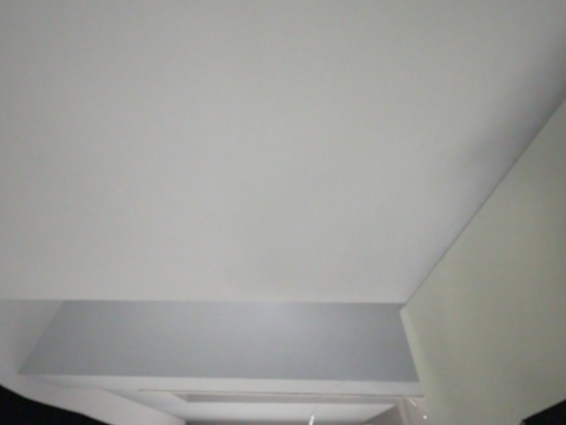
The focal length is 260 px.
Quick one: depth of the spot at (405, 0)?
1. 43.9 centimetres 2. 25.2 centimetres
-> 2. 25.2 centimetres
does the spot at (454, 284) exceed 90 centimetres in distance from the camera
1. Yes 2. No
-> 2. No
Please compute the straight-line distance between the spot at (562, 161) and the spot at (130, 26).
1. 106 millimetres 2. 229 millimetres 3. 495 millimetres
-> 3. 495 millimetres
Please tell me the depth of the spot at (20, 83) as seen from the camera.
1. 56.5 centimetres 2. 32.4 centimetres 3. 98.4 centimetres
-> 2. 32.4 centimetres
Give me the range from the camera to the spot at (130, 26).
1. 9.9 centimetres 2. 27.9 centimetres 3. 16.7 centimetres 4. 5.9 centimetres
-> 2. 27.9 centimetres
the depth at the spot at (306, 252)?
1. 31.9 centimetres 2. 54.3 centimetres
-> 2. 54.3 centimetres
